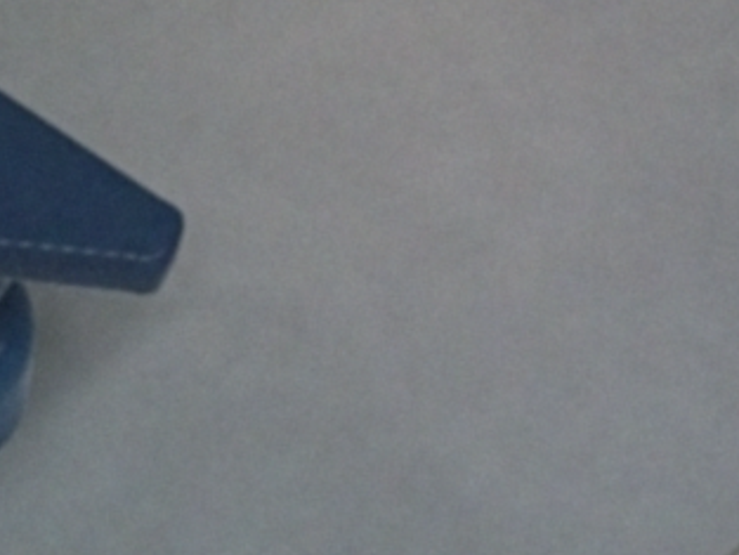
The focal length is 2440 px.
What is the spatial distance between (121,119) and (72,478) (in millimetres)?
74

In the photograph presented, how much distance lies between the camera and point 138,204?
1.131ft

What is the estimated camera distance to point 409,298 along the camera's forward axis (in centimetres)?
42.1

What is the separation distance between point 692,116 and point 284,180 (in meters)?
0.083

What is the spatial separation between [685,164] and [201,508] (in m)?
0.121

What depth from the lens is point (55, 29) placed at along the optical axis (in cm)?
44.0

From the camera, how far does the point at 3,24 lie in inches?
17.26

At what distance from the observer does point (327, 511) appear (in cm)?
39.2

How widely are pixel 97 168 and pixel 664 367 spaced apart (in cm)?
12.2

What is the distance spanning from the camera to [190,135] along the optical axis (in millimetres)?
432

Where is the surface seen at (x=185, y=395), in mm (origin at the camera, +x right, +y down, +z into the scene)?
(-30, 19, 400)

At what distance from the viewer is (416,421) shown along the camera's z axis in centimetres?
40.6

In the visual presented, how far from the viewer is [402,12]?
46.0 cm

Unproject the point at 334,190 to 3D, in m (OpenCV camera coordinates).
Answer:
(-0.006, -0.015, 0.432)

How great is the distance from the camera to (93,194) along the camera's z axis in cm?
34.4

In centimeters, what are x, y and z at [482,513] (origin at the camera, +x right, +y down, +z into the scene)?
(1.8, 3.8, 39.8)
